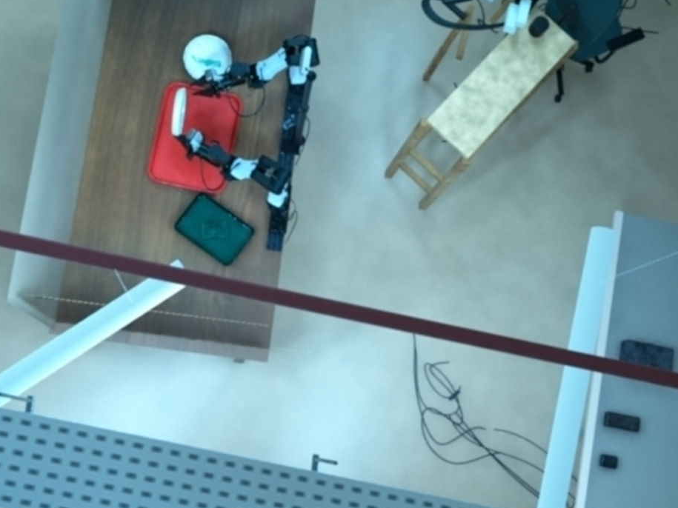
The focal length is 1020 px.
> Camera distance of the spot at pixel (161, 202) (cm)? Round it. Write numbers in words.
Three hundred eighty-nine centimetres.
> Depth of the spot at pixel (546, 263) from the viewer (cm)? Round it. Write numbers in words.
Four hundred eighty-five centimetres.
> Tell me: the spot at pixel (79, 384) or the dark tray seen at (190, 224), which is nearer the camera?
The dark tray seen at (190, 224).
> For the log: distance between the spot at pixel (321, 8) and the dark tray seen at (190, 224) (cm)? Round it. Write numbers in words.
One hundred fifty-eight centimetres.
